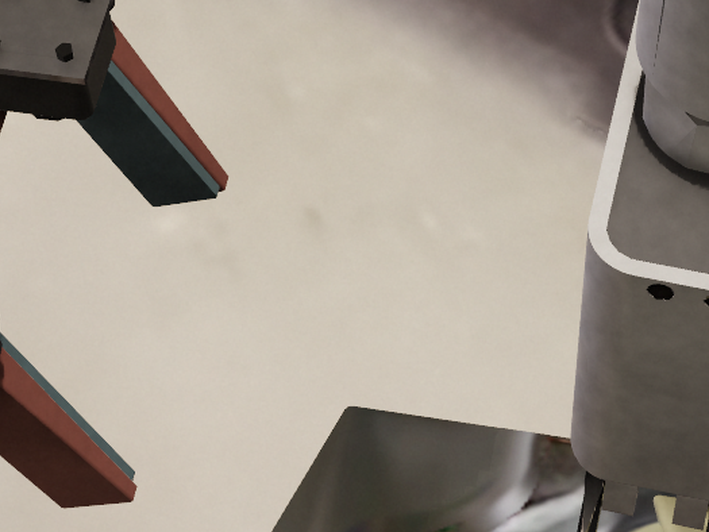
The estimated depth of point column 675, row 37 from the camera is 68.3 cm.
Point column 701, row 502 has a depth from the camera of 77.2 cm.
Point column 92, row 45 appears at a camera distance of 76.6 cm.
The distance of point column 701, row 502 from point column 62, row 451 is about 14.8 cm.
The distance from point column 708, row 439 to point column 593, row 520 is 5.7 cm.
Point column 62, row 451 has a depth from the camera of 82.3 cm.
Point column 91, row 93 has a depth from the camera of 77.4 cm.
